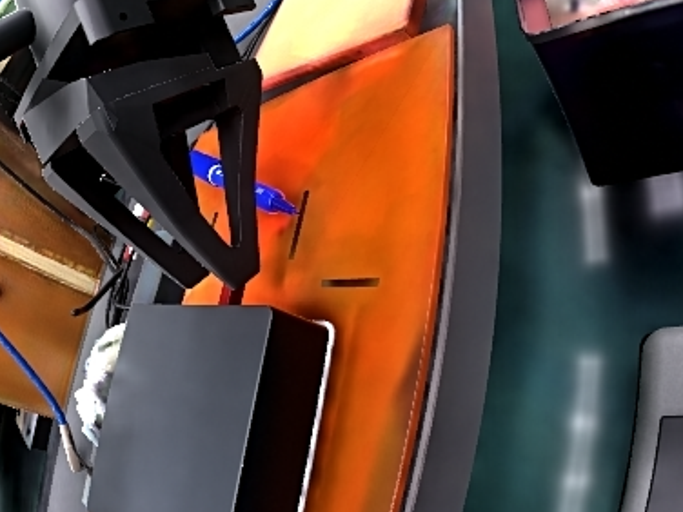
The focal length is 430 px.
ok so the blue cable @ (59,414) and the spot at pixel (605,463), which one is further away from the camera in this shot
The spot at pixel (605,463).
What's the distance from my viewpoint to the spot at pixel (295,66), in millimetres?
Its depth is about 223 millimeters.
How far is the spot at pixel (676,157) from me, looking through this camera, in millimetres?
Estimated at 673 millimeters.
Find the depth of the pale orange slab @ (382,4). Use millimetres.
Estimated at 190 millimeters.
